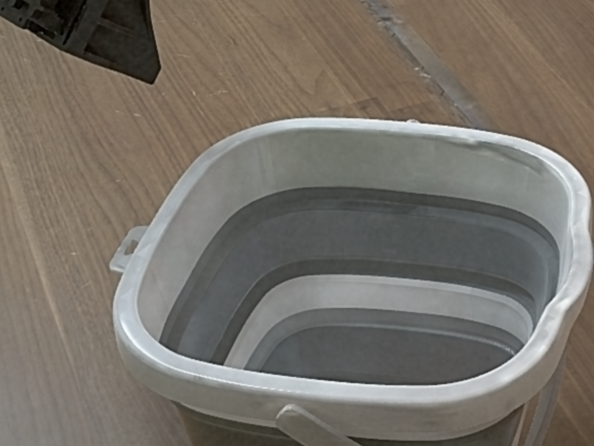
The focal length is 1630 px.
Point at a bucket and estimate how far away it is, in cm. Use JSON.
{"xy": [391, 271], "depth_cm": 99.3}
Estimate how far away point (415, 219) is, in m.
0.972
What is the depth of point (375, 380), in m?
1.023
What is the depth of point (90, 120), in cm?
134.5
